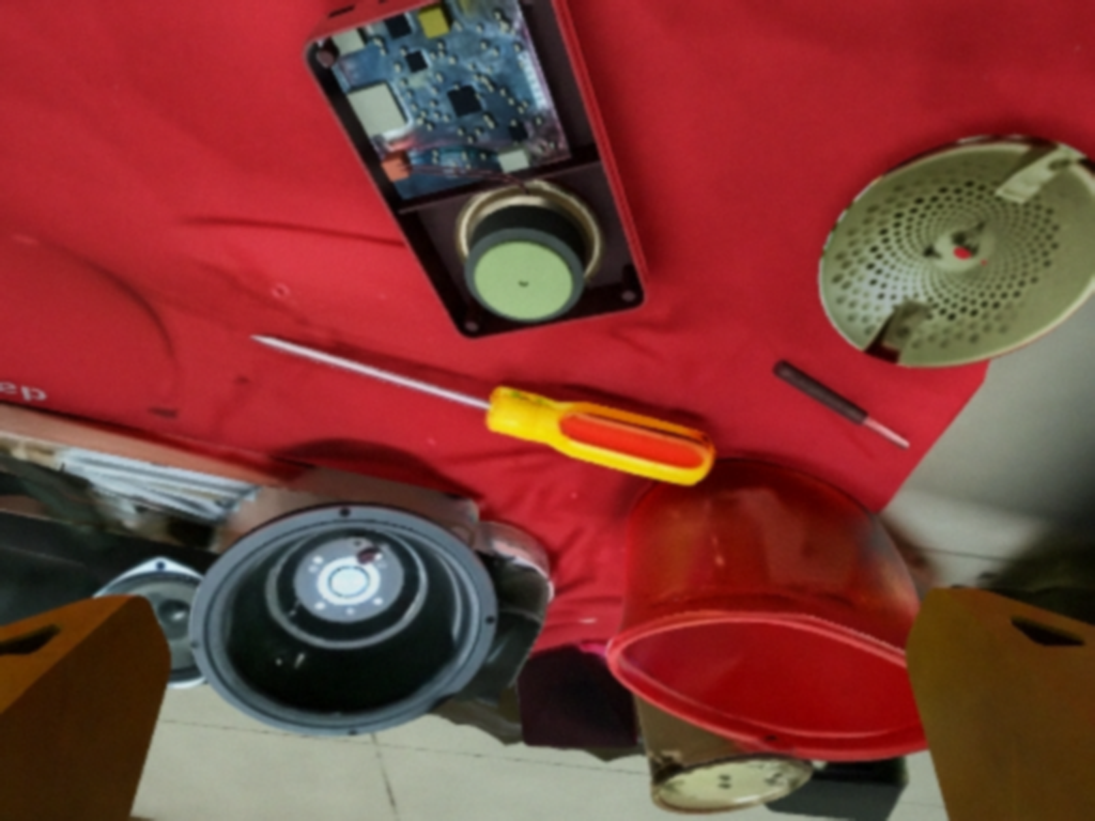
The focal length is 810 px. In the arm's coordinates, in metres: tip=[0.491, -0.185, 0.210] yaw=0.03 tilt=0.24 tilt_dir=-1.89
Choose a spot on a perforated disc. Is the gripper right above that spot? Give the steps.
Perforated disc: pixel (916, 302)
Spot straight below the gripper: (600, 20)
Error right in the picture ≈ 0.111 m
Error up in the picture ≈ -0.088 m
Picture right, in the arm's axes = (cos(yaw), sin(yaw)) = (cos(0.03), sin(0.03)) = (1.000, 0.030)
Picture up, in the arm's axes = (-sin(yaw), cos(yaw)) = (-0.030, 1.000)
Move = error right · picture right + error up · picture up = 0.111 · (1.000, 0.030) + (-0.088) · (-0.030, 1.000) = (0.114, -0.085) m
Target = tip + move = (0.491, -0.185) + (0.114, -0.085) = (0.605, -0.270) m
Distance to move = √(0.114² + (-0.085)²) = 0.142 m
Lined up (within 0.02 m)? 0.142 ≥ 0.02, so no
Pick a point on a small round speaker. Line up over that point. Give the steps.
Small round speaker: pixel (563, 244)
Spot straight below the gripper: (600, 20)
Error right in the picture ≈ -0.007 m
Error up in the picture ≈ -0.055 m
Picture right, in the arm's axes = (cos(yaw), sin(yaw)) = (cos(0.03), sin(0.03)) = (1.000, 0.030)
Picture up, in the arm's axes = (-sin(yaw), cos(yaw)) = (-0.030, 1.000)
Move = error right · picture right + error up · picture up = -0.007 · (1.000, 0.030) + (-0.055) · (-0.030, 1.000) = (-0.005, -0.055) m
Target = tip + move = (0.491, -0.185) + (-0.005, -0.055) = (0.486, -0.240) m
Distance to move = √((-0.005)² + (-0.055)²) = 0.055 m
Lined up before the move (within 0.02 m)? 0.055 ≥ 0.02, so no
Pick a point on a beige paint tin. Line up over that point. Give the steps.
Beige paint tin: pixel (687, 764)
Spot straight below the gripper: (600, 20)
Error right in the picture ≈ 0.064 m
Error up in the picture ≈ -0.331 m
Picture right, in the arm's axes = (cos(yaw), sin(yaw)) = (cos(0.03), sin(0.03)) = (1.000, 0.030)
Picture up, in the arm's axes = (-sin(yaw), cos(yaw)) = (-0.030, 1.000)
Move = error right · picture right + error up · picture up = 0.064 · (1.000, 0.030) + (-0.331) · (-0.030, 1.000) = (0.074, -0.329) m
Target = tip + move = (0.491, -0.185) + (0.074, -0.329) = (0.565, -0.514) m
Distance to move = √(0.074² + (-0.329)²) = 0.337 m
Lined up before the move (within 0.02 m)? 0.337 ≥ 0.02, so no
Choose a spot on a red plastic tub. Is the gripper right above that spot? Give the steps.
Red plastic tub: pixel (726, 633)
Spot straight below the gripper: (600, 20)
Error right in the picture ≈ 0.082 m
Error up in the picture ≈ -0.305 m
Picture right, in the arm's axes = (cos(yaw), sin(yaw)) = (cos(0.03), sin(0.03)) = (1.000, 0.030)
Picture up, in the arm's axes = (-sin(yaw), cos(yaw)) = (-0.030, 1.000)
Move = error right · picture right + error up · picture up = 0.082 · (1.000, 0.030) + (-0.305) · (-0.030, 1.000) = (0.091, -0.303) m
Target = tip + move = (0.491, -0.185) + (0.091, -0.303) = (0.582, -0.488) m
Distance to move = √(0.091² + (-0.303)²) = 0.316 m
Lined up (within 0.02 m)? 0.316 ≥ 0.02, so no
